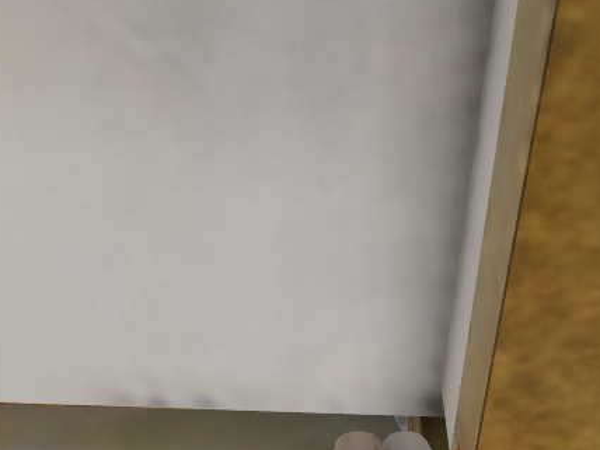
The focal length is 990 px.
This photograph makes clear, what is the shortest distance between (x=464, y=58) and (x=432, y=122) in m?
0.027

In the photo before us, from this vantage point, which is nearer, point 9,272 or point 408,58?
point 408,58

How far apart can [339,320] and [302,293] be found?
21 millimetres

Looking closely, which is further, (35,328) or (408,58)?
(35,328)

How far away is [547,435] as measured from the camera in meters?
0.290

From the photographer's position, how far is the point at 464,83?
353mm

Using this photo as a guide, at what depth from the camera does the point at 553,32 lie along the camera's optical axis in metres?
0.226

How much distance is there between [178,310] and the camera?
1.356 ft

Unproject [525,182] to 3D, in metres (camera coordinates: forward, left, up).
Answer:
(0.247, -0.056, 0.011)

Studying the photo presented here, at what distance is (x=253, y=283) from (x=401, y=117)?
3.76 inches

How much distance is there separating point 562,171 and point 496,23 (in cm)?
10.3

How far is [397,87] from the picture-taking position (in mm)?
354

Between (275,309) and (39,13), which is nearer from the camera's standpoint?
(39,13)

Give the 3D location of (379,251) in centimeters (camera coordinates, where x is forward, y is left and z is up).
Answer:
(39.4, -3.2, -1.1)

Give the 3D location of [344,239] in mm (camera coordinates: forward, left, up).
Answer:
(391, -18, -6)

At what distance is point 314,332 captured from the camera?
16.46 inches

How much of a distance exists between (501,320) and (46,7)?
7.42 inches

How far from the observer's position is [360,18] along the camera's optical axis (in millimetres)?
341

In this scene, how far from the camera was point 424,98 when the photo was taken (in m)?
0.357

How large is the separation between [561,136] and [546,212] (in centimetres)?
2.1

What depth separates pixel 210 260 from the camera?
399 millimetres
